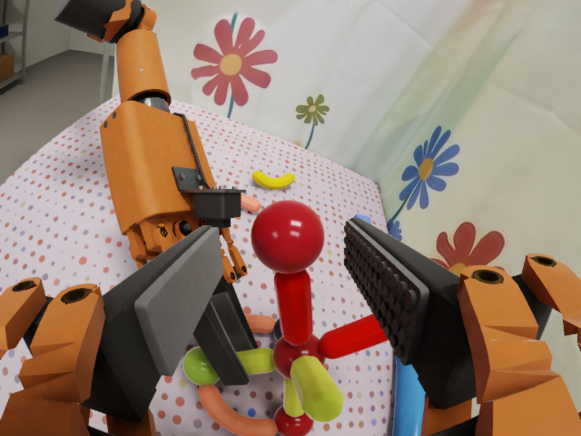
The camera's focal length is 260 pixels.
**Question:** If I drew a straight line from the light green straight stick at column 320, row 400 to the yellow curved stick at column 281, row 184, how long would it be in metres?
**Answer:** about 0.347 meters

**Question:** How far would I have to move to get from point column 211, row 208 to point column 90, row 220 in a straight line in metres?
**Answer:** about 0.200 meters

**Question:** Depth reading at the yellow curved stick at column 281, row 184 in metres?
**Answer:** about 0.408 meters

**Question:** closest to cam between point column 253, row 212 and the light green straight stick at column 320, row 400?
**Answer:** the light green straight stick at column 320, row 400

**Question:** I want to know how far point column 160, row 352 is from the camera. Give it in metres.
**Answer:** about 0.044 meters

